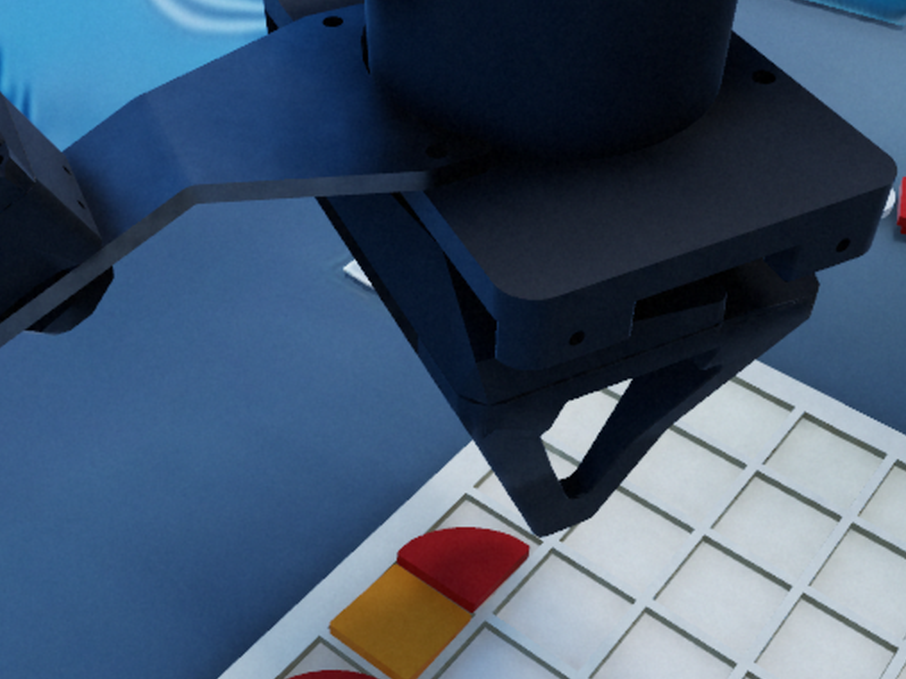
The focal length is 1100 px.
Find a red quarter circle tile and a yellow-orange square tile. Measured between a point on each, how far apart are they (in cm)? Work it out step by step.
Red quarter circle tile: at (492, 553), depth ≈ 28.4 cm
Yellow-orange square tile: at (399, 637), depth ≈ 26.6 cm
Gap in the image plane ≈ 2.9 cm
Depth gap = 28.4 - 26.6 = 1.8 cm
Straight-line distance = sqrt(gap in the image plane^2 + depth gap^2) = sqrt(2.9^2 + 1.8^2) = 3.4 cm
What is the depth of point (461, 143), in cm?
15.7
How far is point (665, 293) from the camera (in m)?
0.174
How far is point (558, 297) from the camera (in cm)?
14.1
